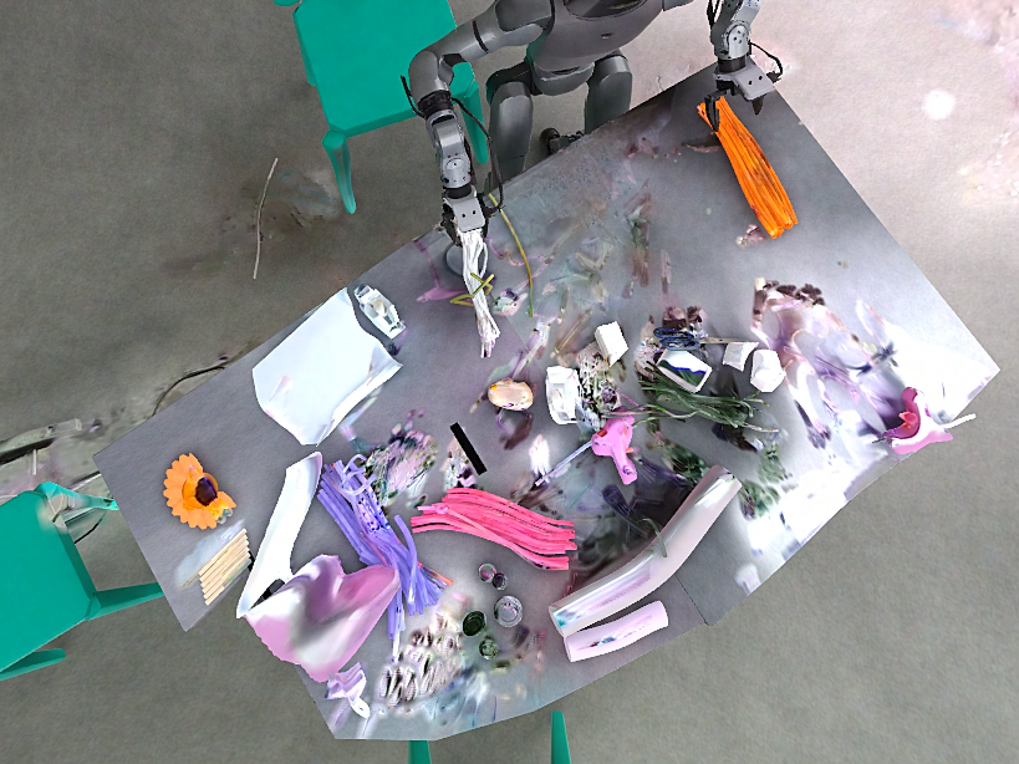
The real width of the white paper near [334, 355] is about 0.25m.
As the crow flies, the pink glue gun near [615, 432] to the orange flower near [198, 493] is 0.79m.
